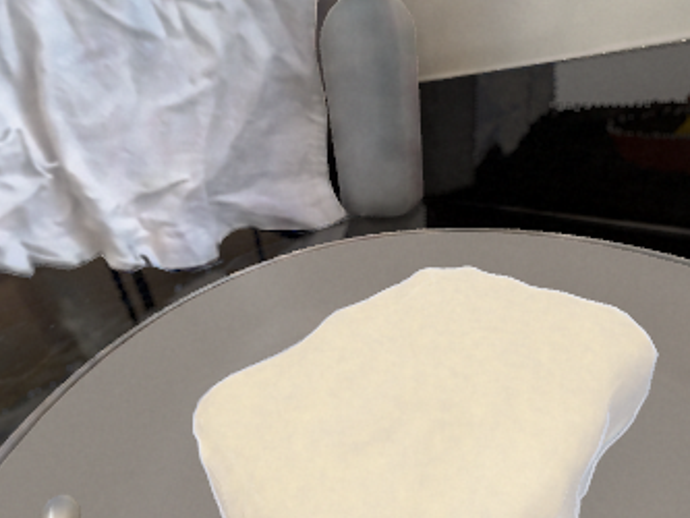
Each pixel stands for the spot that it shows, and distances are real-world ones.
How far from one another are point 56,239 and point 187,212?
72 mm

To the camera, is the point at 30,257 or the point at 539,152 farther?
the point at 539,152

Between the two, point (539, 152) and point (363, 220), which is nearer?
point (539, 152)

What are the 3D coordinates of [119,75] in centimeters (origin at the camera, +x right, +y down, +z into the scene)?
(-12.8, -10.3, 21.8)

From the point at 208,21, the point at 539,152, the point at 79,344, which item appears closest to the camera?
the point at 79,344

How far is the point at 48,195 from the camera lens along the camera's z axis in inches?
8.18

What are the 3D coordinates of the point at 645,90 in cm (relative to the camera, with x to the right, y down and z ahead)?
(16.5, -9.2, 21.0)

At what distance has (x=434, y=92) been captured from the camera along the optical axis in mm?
311

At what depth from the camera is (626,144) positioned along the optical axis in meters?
0.224

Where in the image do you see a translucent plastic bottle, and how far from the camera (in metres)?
(388, 162), 0.295 metres

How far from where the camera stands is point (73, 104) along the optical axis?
20.6 centimetres

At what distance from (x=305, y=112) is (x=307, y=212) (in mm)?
76

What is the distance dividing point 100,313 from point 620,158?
12.78 inches

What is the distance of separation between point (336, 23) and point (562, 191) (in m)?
0.197

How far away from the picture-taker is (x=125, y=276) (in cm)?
27.3

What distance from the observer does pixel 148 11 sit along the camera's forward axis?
22.0 centimetres

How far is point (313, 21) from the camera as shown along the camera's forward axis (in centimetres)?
29.0

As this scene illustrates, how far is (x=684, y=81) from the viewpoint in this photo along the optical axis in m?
0.197
